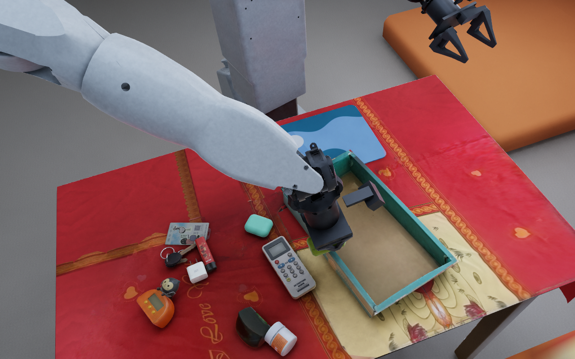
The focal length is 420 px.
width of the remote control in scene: 5.4 centimetres
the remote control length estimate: 13.4 centimetres
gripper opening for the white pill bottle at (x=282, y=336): 4.0 centimetres
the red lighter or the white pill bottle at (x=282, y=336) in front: The white pill bottle
